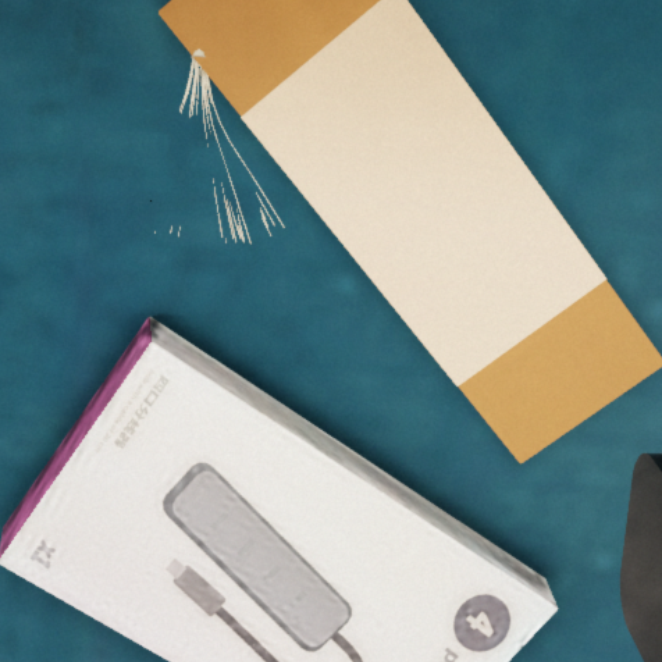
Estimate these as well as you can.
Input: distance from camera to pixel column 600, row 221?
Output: 34.9cm
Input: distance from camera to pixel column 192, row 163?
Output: 34.0cm
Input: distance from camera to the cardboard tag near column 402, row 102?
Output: 33.2cm
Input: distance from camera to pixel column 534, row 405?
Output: 36.8cm
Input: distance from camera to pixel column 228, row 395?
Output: 34.3cm
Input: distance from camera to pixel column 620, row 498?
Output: 38.4cm
